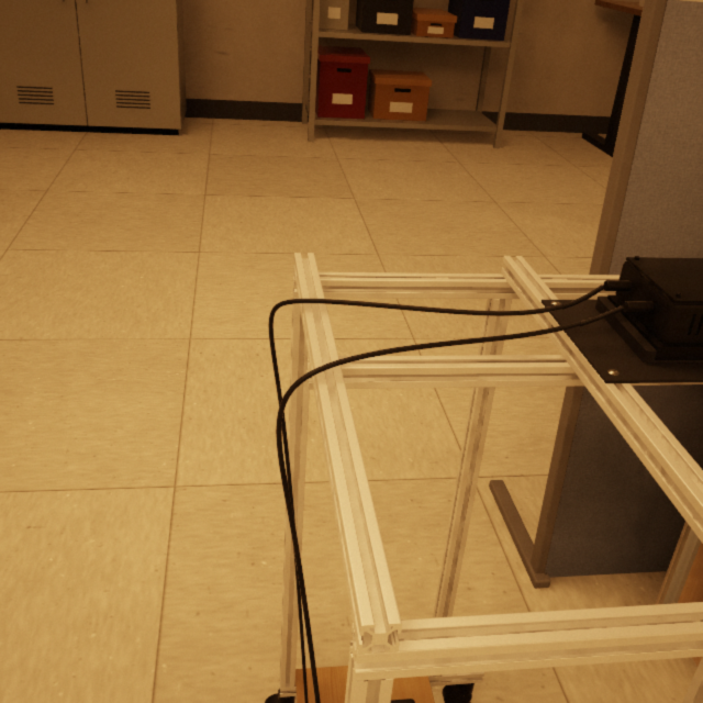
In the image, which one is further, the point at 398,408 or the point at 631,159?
the point at 398,408

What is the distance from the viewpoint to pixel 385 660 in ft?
1.223

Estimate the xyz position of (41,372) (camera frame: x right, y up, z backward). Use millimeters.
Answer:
(-747, -52, -1838)

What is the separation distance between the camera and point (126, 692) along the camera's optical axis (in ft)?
3.629

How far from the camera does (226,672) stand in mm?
1147

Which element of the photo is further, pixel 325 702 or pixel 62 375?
pixel 62 375

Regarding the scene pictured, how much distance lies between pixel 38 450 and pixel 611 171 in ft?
4.002

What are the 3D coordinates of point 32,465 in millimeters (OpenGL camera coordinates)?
(-642, -229, -1536)

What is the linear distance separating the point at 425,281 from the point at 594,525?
2.456 ft

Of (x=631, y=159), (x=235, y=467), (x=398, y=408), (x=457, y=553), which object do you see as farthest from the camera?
(x=398, y=408)

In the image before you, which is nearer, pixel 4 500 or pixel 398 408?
pixel 4 500

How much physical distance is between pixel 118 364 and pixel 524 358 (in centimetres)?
145.3

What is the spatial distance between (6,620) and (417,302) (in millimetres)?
1470

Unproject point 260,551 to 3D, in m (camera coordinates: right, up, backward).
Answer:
(-0.163, -0.360, -1.370)

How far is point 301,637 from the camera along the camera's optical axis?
87.0 cm

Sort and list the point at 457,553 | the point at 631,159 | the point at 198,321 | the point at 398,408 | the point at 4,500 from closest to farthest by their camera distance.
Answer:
the point at 457,553 < the point at 631,159 < the point at 4,500 < the point at 398,408 < the point at 198,321

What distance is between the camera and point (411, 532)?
4.730 ft

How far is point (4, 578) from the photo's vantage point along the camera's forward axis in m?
1.276

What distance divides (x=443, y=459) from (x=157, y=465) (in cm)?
60.1

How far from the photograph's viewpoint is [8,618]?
1.205 m

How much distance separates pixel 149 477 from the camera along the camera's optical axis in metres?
1.528

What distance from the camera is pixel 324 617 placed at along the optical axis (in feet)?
4.100

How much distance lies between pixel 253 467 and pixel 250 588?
1.079ft
